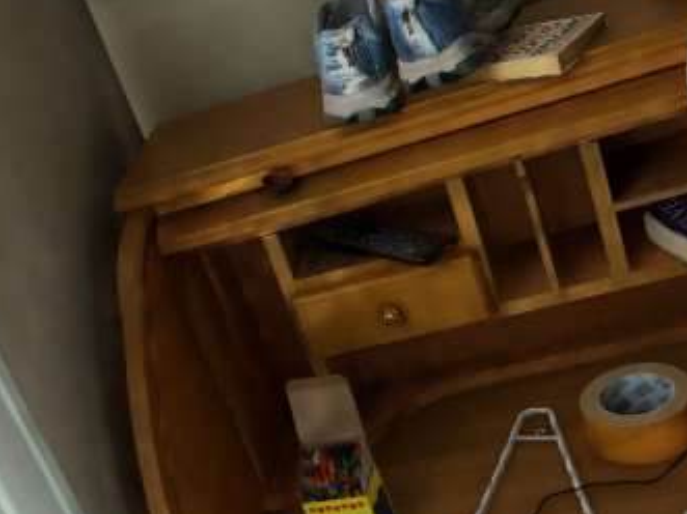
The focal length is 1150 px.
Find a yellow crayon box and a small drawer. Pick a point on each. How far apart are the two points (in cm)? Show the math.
Yellow crayon box: at (322, 415), depth: about 122.8 cm
Small drawer: at (397, 318), depth: about 126.0 cm
Offset across the image: about 13.4 cm
Depth offset = 126.0 - 122.8 = 3.2 cm
Distance = sqrt(offset across the image^2 + depth offset^2) = sqrt(13.4^2 + 3.2^2) = 13.8 cm
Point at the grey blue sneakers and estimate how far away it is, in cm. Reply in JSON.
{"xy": [445, 30], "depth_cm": 108.6}
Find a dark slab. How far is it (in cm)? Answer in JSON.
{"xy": [331, 237], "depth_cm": 132.4}
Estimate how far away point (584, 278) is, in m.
1.249
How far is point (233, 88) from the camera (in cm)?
145.0
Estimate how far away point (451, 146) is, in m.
1.146
